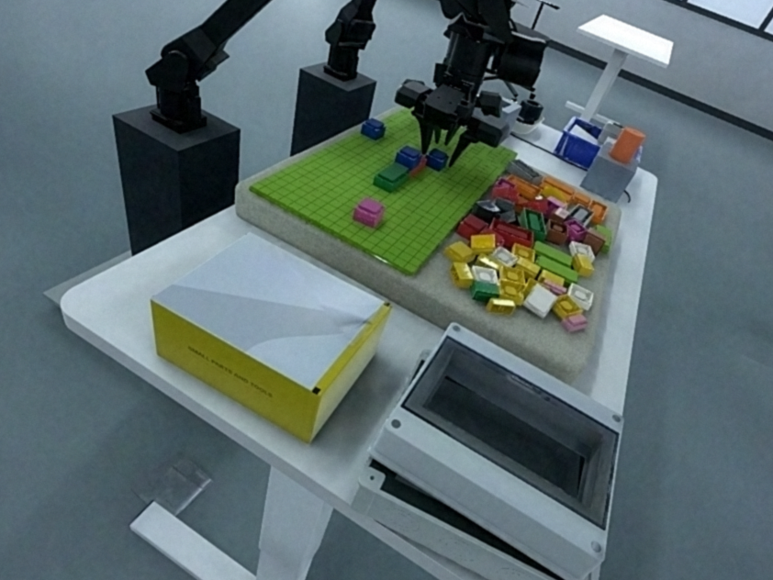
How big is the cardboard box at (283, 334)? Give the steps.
Real size: about 19.5 cm
Edges: (184, 276), (357, 378)
Size in the image = sqrt((357 - 184)^2 + (378 - 276)^2) = 201 px
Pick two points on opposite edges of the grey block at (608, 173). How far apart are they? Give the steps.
Real size: about 9.0 cm
Edges: (591, 164), (628, 183)
Size in the image = sqrt((628 - 591)^2 + (183 - 164)^2) = 42 px
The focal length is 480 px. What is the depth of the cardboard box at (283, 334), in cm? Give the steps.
Distance = focal length * real size / size in the image = 480 * 19.5 / 201 = 46.6 cm
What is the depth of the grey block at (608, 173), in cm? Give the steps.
Distance = focal length * real size / size in the image = 480 * 9.0 / 42 = 102.9 cm
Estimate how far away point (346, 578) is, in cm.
104.7
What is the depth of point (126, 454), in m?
1.113
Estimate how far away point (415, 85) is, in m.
0.778
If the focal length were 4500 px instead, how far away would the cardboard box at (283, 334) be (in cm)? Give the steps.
Distance = focal length * real size / size in the image = 4500 * 19.5 / 201 = 436.6 cm
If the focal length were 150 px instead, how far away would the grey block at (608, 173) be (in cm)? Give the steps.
Distance = focal length * real size / size in the image = 150 * 9.0 / 42 = 32.1 cm
